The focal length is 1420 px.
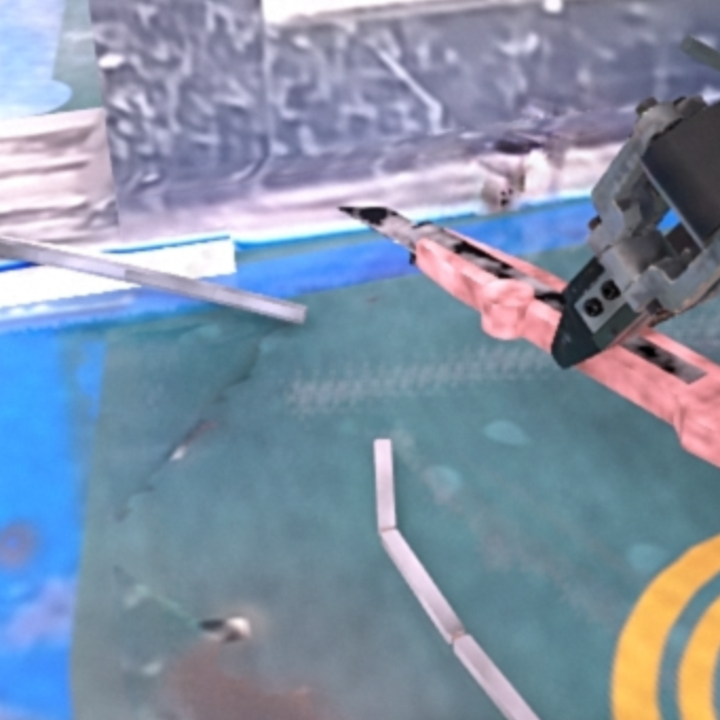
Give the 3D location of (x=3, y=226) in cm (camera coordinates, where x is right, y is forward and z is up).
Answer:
(-14.7, 57.7, 5.5)

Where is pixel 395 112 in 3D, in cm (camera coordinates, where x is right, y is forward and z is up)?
(1.4, 58.5, 10.1)

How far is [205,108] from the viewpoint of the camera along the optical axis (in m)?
0.56

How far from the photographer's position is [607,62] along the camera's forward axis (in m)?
0.59

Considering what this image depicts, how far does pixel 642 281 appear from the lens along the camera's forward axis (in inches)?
13.87

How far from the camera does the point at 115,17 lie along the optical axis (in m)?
0.54

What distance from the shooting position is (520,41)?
1.904 feet

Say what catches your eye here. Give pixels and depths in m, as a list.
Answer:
- segmented strip [393, 541]: 0.422 m

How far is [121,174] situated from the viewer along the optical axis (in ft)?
1.87

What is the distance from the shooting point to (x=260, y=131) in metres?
0.57

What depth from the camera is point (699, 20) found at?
0.59 m
